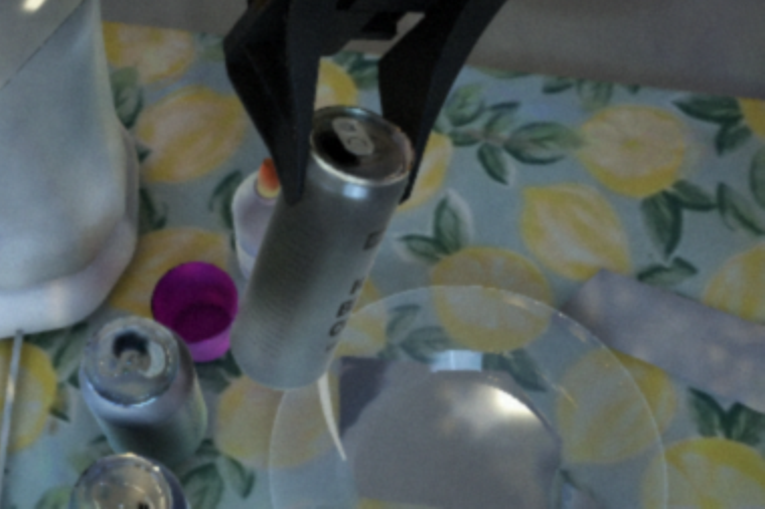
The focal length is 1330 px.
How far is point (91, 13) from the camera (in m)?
0.657
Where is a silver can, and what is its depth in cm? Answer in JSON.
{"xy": [367, 165], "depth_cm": 61.8}
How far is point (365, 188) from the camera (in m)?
0.611
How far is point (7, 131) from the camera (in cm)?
64.7
